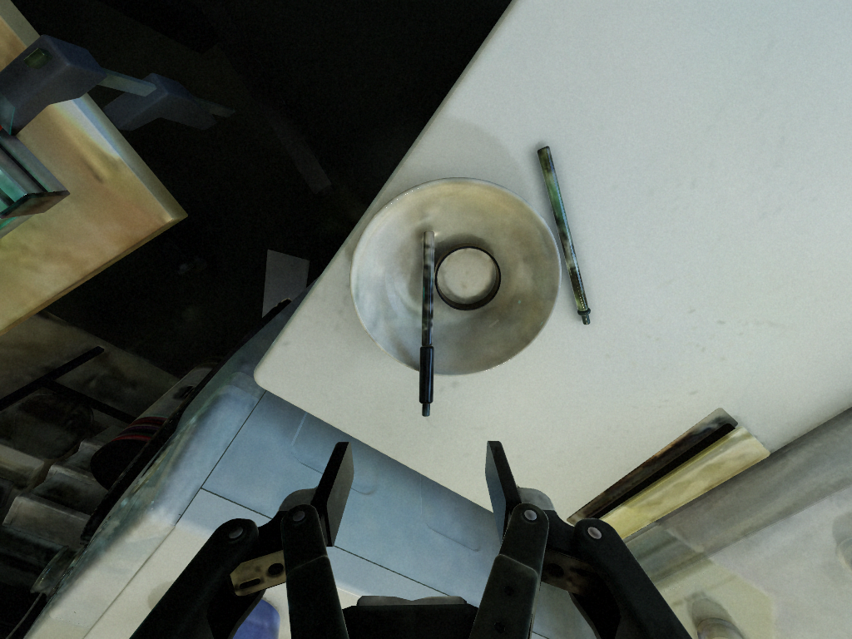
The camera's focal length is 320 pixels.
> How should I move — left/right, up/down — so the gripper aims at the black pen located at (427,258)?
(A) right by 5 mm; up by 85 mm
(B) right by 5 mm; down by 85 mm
A
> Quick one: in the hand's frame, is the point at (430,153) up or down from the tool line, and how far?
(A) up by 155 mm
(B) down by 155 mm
A
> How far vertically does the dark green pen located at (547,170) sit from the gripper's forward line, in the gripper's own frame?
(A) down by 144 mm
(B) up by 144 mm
B
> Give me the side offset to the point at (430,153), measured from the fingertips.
right by 7 mm
